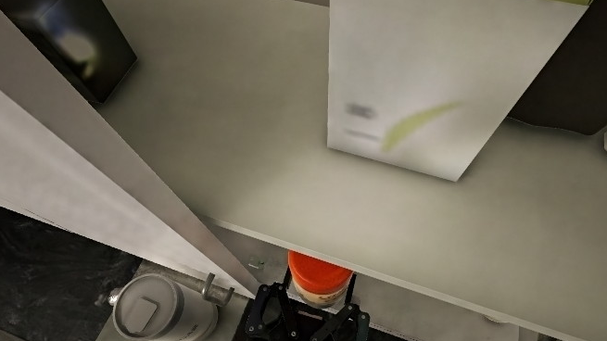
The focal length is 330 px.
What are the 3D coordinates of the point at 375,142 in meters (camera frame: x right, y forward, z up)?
(0.060, 0.266, 0.023)

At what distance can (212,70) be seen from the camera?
356mm

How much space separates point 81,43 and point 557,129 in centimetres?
44.0

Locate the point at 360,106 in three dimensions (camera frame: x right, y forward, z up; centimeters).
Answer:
(4.2, 23.7, 4.7)

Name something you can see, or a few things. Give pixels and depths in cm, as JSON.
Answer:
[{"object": "sugar container", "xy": [181, 315], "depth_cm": 41.7}]

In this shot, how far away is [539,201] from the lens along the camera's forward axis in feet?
0.86

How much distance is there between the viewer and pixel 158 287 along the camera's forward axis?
1.365 ft

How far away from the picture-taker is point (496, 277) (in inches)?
9.17

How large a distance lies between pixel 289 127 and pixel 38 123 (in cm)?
20.6

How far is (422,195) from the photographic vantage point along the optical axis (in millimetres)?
269

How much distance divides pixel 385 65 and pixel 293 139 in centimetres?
12.7

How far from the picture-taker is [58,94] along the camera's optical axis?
0.13 meters

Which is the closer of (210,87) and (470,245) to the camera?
(470,245)

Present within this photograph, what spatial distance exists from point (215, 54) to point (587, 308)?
40.3cm

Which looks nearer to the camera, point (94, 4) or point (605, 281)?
point (605, 281)

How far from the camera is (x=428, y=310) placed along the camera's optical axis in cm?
47.2

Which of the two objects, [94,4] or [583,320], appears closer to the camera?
[583,320]

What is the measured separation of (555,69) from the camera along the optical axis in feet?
0.79
